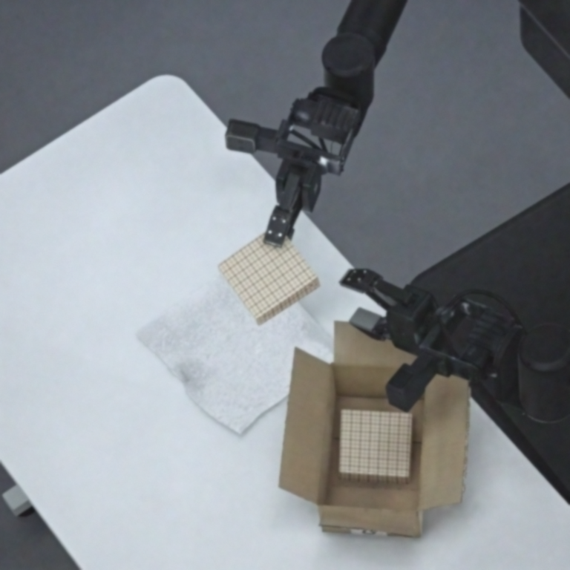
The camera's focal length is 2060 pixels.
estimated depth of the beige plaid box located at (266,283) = 9.4 ft.
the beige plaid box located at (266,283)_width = 0.3 ft.
